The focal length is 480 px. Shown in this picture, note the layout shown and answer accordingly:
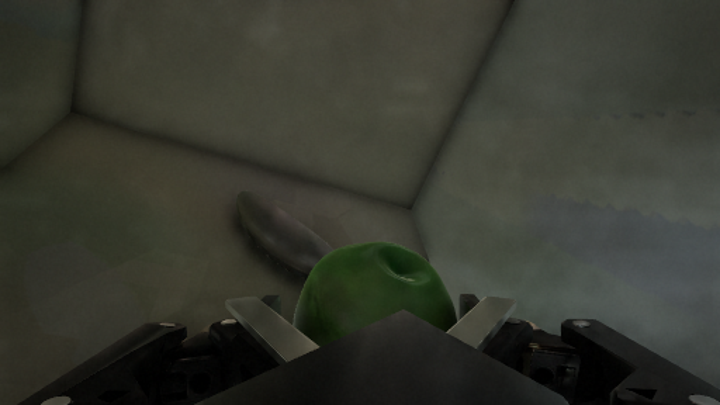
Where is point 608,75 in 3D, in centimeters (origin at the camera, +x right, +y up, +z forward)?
(10.3, 5.3, 20.0)

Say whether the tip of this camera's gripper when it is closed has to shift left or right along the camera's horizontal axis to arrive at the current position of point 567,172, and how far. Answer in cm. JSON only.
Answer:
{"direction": "right", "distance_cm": 8.6}

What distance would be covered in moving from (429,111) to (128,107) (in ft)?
0.642

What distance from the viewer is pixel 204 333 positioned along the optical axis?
15.1 centimetres

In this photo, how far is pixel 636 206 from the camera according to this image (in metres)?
0.168

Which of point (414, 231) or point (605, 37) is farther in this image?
point (414, 231)

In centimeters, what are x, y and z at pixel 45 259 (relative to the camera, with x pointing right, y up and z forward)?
(-12.9, -2.3, 19.8)

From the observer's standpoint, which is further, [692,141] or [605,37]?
[605,37]

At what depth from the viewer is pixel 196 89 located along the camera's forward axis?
0.305 meters

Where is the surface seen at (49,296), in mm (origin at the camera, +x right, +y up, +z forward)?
(-118, -36, 184)

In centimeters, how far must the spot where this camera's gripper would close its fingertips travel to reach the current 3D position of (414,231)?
14.5

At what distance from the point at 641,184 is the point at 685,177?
0.053ft

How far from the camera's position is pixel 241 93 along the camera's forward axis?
1.014 feet

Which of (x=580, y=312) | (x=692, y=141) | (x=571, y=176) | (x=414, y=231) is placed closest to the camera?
(x=692, y=141)

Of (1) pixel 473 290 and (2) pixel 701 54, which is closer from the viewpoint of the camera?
(2) pixel 701 54

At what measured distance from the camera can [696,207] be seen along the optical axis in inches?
5.78

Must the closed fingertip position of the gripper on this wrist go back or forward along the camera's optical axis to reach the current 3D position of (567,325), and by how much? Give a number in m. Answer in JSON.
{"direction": "back", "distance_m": 0.061}

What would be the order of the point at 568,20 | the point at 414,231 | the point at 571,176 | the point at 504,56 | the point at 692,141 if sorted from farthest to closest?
the point at 414,231 > the point at 504,56 > the point at 568,20 > the point at 571,176 > the point at 692,141

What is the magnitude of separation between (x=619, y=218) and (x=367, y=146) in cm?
19.1

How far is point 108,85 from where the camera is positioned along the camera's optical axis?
0.978 feet

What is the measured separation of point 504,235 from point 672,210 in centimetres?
9.1

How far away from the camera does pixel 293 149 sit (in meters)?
0.332

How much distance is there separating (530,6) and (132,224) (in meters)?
0.246

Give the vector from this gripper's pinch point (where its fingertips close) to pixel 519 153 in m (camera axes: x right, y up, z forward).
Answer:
(0.078, 0.071, 0.046)

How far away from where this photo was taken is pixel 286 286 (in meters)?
0.239

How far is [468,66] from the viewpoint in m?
0.316

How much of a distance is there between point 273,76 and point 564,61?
171 millimetres
